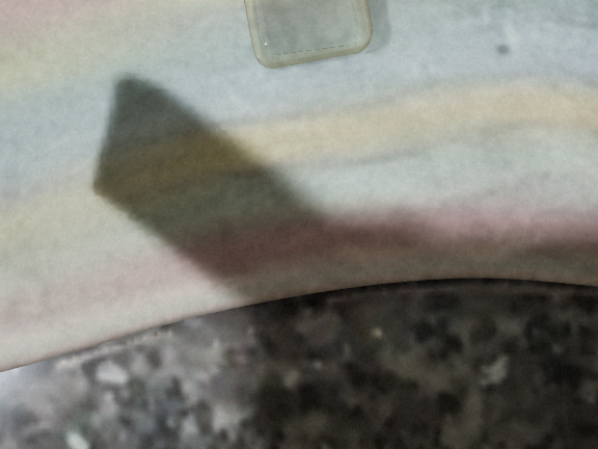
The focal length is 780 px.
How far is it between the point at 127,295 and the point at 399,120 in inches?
2.20

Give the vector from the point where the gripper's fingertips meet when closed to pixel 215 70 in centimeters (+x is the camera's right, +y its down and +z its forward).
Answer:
(-1.5, -1.6, 3.9)

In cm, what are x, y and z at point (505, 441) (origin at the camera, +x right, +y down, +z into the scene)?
(3.7, 3.9, 14.0)

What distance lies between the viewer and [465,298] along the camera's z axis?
0.14m

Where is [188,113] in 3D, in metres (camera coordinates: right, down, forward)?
(-0.019, -0.019, 0.136)

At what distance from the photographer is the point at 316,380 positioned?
0.460ft

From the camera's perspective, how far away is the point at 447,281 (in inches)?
5.51

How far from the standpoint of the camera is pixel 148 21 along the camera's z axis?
0.444ft

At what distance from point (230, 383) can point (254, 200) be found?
3.4cm

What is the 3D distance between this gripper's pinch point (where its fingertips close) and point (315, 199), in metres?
0.04

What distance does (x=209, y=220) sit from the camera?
135 mm

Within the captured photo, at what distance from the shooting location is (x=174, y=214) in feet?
0.44

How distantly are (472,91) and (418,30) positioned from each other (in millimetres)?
14

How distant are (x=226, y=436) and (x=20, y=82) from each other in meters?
0.07

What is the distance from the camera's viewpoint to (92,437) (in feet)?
0.46

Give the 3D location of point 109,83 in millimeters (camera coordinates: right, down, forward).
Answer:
(-33, -24, 136)

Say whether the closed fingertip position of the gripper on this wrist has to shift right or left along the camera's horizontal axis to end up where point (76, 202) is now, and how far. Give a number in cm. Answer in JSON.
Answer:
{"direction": "left", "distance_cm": 3.9}

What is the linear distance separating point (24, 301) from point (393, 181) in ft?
0.22

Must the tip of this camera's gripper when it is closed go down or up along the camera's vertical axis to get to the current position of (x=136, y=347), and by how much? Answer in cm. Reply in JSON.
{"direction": "down", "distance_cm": 3.3}

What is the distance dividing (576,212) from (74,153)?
0.287 ft

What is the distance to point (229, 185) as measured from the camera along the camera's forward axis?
135mm

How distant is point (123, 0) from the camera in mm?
136
